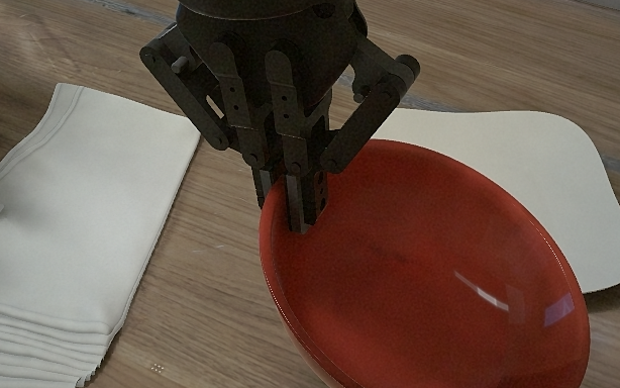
**What's the range from the camera to the surface at (233, 263)? (in inches)**
24.9

**Compare the depth of the white cloth at (79, 204) and the surface at (278, 24). Which is farther?**
white cloth at (79, 204)

**From the camera's point of view, is the surface at (565, 282) or the surface at (369, 72) farther away?**
surface at (565, 282)

**Depth reading at the surface at (134, 38)? (in inches)**
33.6

**From this vantage point, how far off is the surface at (128, 44)? (in inches)**
33.2

**Guess how far the surface at (487, 115) is from the lens. (in inches)**
29.6

**Estimate the distance that separates the surface at (128, 44) and the white cloth at (79, 204). (in inches)**
9.3

